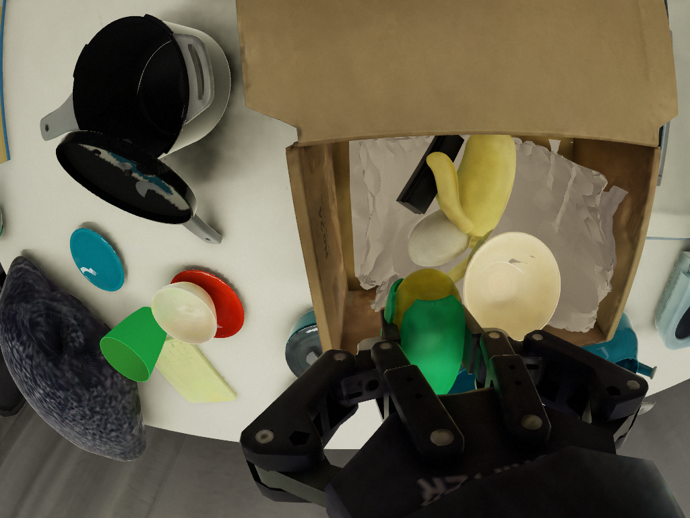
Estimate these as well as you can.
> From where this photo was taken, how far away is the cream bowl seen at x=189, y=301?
approx. 351 millimetres
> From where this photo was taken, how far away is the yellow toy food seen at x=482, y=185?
approx. 198 millimetres
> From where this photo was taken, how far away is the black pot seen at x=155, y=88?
approx. 238 millimetres
